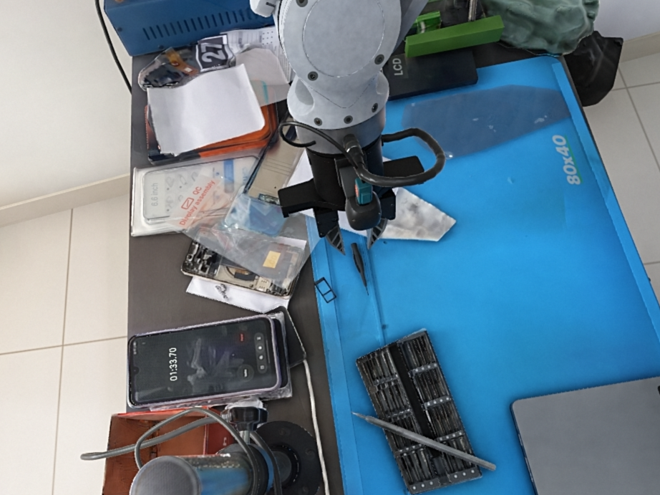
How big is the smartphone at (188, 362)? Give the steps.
True size ~ 16.6 cm
Opposite edges: (127, 371), (277, 351)
Size in pixels = sqrt((277 - 127)**2 + (371 - 351)**2) = 151 px
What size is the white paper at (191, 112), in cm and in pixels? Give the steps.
True size ~ 14.3 cm
Opposite edges: (149, 126), (254, 93)
Size in pixels = sqrt((254 - 149)**2 + (126 - 93)**2) = 110 px
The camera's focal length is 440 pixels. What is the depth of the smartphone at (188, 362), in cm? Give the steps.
Depth = focal length * true size / size in pixels = 440 * 16.6 / 151 = 48.4 cm
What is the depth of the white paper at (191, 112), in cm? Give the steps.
Depth = focal length * true size / size in pixels = 440 * 14.3 / 110 = 57.2 cm
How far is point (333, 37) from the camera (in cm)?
27.2
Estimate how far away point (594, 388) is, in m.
0.452
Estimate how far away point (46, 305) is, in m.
1.435
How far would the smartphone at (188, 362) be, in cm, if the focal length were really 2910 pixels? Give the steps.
Depth = focal length * true size / size in pixels = 2910 * 16.6 / 151 = 319.9 cm
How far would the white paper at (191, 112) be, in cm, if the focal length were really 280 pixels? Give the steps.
Depth = focal length * true size / size in pixels = 280 * 14.3 / 110 = 36.4 cm
